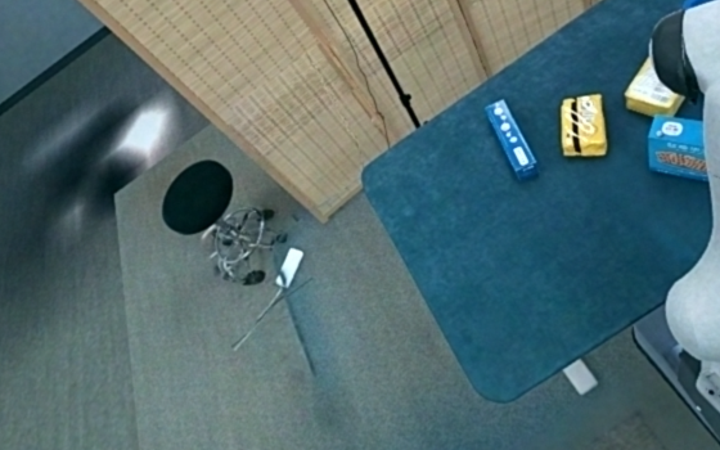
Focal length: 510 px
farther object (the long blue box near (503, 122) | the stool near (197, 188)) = stool
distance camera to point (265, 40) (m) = 1.65
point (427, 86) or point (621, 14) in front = point (621, 14)
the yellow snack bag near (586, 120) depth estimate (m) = 1.14
